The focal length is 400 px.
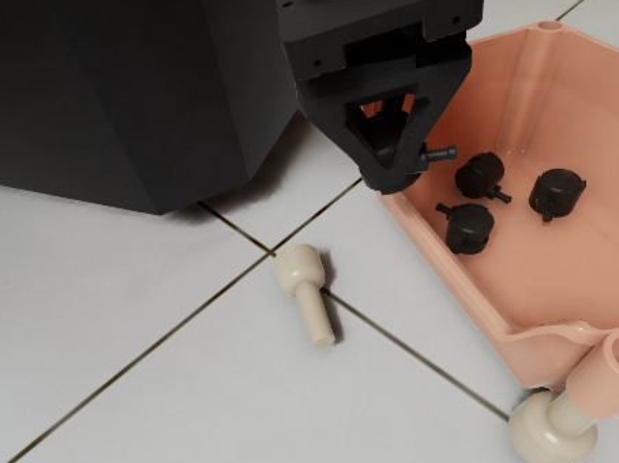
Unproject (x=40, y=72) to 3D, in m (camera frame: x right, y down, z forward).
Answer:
(-0.186, -0.108, 0.282)

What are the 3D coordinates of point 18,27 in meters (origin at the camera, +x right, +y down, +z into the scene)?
(-0.184, -0.127, 0.260)

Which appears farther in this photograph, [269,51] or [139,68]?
[269,51]

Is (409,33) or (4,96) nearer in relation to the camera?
(409,33)

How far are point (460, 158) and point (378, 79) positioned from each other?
1.040ft

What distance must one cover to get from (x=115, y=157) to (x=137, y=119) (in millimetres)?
41

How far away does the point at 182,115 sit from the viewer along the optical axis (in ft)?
1.030

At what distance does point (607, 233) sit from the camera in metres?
0.357

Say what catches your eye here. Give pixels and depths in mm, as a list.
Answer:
- black caster [554, 196]: 356 mm
- cream leg [571, 433]: 203 mm

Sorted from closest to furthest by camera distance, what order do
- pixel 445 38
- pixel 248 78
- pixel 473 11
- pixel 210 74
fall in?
pixel 473 11 → pixel 445 38 → pixel 210 74 → pixel 248 78

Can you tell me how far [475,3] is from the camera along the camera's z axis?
128mm

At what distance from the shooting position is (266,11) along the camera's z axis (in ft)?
1.187

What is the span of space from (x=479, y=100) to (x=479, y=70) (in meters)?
0.031

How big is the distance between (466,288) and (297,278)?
12.6 centimetres

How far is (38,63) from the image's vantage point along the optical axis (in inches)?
10.85

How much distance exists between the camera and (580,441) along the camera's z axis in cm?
20.5

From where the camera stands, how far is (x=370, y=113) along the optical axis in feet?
1.171

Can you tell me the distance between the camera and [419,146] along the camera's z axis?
0.649 ft
